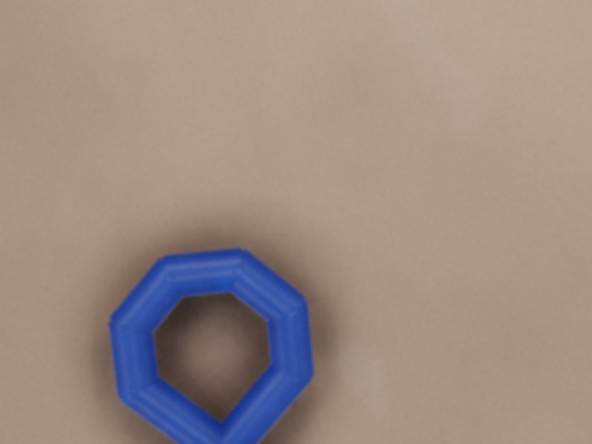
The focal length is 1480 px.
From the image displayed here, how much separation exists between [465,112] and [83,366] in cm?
5.4

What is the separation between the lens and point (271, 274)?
0.556 ft

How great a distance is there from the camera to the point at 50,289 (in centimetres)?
17.3

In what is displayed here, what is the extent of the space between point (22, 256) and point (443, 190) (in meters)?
0.049

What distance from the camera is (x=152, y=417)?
17.1cm

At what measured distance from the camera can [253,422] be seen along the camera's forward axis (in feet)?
0.563

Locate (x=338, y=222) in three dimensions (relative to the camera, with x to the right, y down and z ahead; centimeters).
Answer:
(0.5, 0.0, 17.4)

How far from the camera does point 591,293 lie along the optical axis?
178mm

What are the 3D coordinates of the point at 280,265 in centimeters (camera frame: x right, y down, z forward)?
(-0.2, 0.5, 17.5)

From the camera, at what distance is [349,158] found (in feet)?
0.566

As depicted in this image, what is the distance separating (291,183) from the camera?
0.173 meters

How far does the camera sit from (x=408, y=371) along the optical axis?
178 millimetres

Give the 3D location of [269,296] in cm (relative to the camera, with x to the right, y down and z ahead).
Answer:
(-0.3, 0.9, 16.9)

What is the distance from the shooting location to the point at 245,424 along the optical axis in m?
0.172
